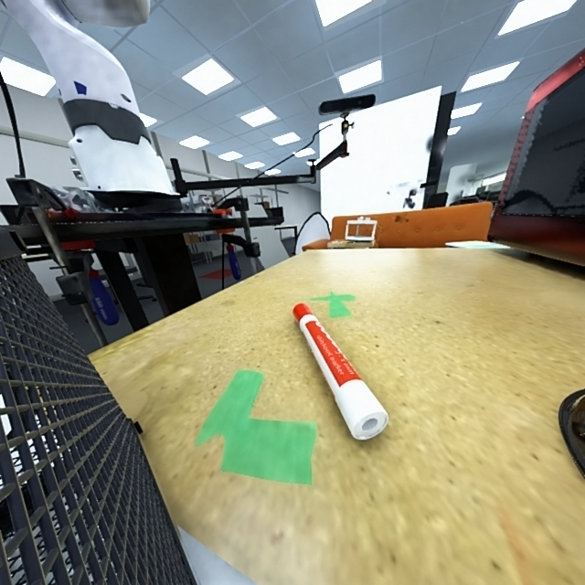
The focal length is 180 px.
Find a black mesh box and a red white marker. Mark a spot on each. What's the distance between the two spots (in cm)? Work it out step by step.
Black mesh box: at (143, 527), depth ≈ 3.6 cm
Red white marker: at (366, 407), depth ≈ 7.8 cm
Gap in the image plane ≈ 6.2 cm
Depth gap = 7.8 - 3.6 = 4.2 cm
Total distance = sqrt(gap in the image plane^2 + depth gap^2) = sqrt(6.2^2 + 4.2^2) = 7.5 cm
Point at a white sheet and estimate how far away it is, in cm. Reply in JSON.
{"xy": [211, 573], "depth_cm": 5.3}
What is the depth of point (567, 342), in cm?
12.7
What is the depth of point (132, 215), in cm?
29.6
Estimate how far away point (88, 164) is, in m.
0.324
